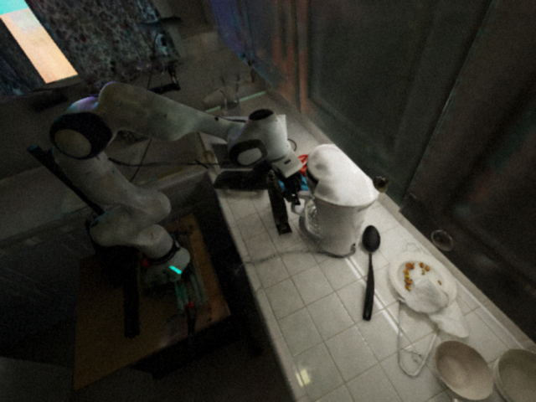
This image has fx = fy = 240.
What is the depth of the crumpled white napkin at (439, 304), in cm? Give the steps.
Physical span ~ 8.9 cm
Edge pixels: (430, 319), (447, 295)
Span in the image = sqrt((447 - 430)**2 + (319 - 295)**2) = 29 px
Depth = focal length * physical span / span in the image = 240 * 8.9 / 29 = 73.7 cm
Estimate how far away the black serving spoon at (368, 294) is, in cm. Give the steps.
Physical span ~ 18.0 cm
Edge pixels: (366, 320), (372, 263)
Span in the image = sqrt((372 - 366)**2 + (320 - 263)**2) = 57 px
Depth = focal length * physical span / span in the image = 240 * 18.0 / 57 = 75.8 cm
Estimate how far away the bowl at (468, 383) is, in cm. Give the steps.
Physical span ~ 11.7 cm
Edge pixels: (447, 386), (479, 354)
Span in the image = sqrt((479 - 447)**2 + (386 - 354)**2) = 45 px
Depth = focal length * physical span / span in the image = 240 * 11.7 / 45 = 62.4 cm
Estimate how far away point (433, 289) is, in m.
0.698
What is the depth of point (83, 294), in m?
1.103
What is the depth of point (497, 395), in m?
0.604
